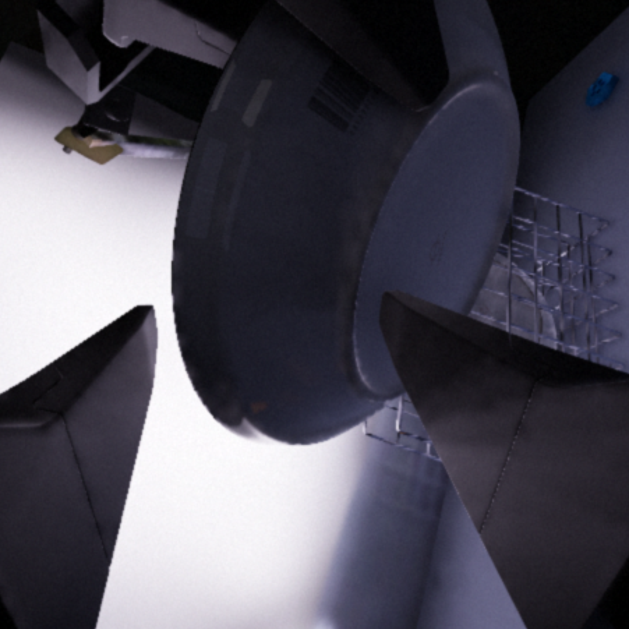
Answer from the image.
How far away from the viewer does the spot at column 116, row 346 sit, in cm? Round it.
Depth: 8 centimetres.
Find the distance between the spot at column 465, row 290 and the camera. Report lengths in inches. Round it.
It's roughly 7 inches from the lens.
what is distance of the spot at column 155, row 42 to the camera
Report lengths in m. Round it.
About 0.10 metres from the camera.
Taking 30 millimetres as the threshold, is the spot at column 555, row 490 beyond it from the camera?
Yes
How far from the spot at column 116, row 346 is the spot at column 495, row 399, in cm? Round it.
Just about 7 centimetres.
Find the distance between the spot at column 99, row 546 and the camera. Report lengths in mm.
It's 69 millimetres away.
